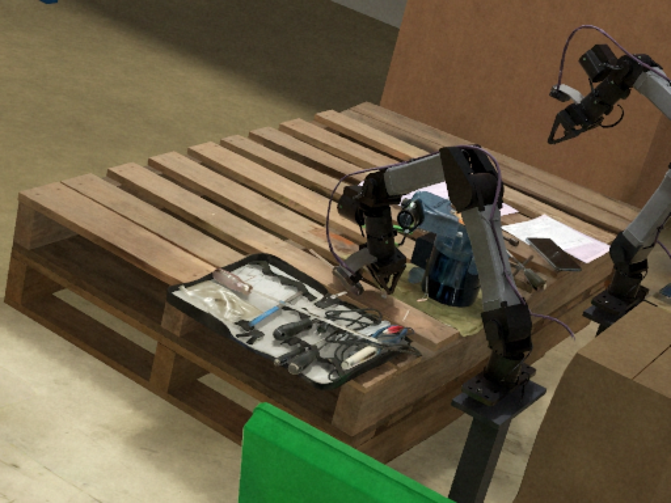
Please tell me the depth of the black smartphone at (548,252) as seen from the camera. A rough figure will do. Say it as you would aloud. three hundred twenty-eight centimetres
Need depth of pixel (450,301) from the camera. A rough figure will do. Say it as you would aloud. two hundred eighty-seven centimetres
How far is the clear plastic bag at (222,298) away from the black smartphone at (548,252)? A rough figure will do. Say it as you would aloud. ninety-nine centimetres
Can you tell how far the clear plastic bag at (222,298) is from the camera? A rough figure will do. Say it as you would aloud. two hundred sixty-three centimetres
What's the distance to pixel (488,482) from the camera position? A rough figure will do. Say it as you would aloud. two hundred sixty-four centimetres
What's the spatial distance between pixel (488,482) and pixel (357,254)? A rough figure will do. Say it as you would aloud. fifty-four centimetres
